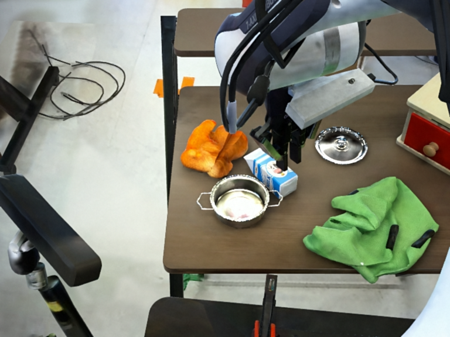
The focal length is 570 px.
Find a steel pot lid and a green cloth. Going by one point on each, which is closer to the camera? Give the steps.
Steel pot lid: at (331, 147), depth ≈ 106.9 cm
Green cloth: at (377, 220), depth ≈ 92.0 cm
Depths: 92.0 < 106.9
Answer: green cloth
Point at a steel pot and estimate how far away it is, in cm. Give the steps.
Position in the image: (251, 197)
Opposite edges: (225, 224), (253, 177)
Size in the image = √((253 - 225)² + (224 - 177)²) = 55 px
True size ≈ 9.8 cm
Distance = focal length × true size / size in the image = 570 × 9.8 / 55 = 101.6 cm
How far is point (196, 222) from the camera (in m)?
0.965
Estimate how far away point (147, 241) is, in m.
1.791
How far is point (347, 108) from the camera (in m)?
1.147
